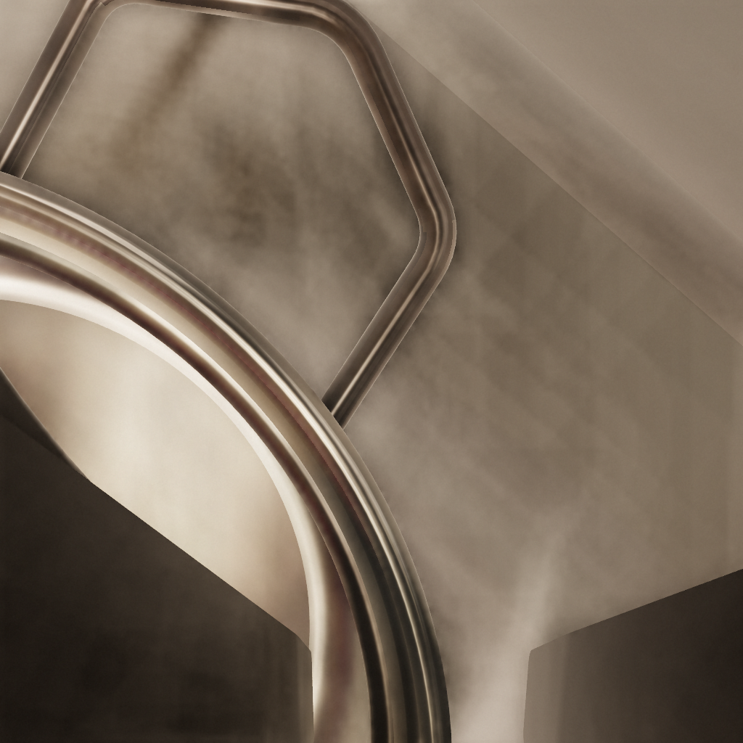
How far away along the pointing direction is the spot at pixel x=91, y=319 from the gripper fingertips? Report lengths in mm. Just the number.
18
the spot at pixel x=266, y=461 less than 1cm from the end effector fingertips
nope
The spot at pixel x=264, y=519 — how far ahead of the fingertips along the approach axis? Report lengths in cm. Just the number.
1.3
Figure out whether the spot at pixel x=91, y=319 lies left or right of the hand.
left
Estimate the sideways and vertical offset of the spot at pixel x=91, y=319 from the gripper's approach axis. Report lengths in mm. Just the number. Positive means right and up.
(-35, 34)
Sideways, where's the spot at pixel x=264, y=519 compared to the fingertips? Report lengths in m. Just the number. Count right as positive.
-0.017
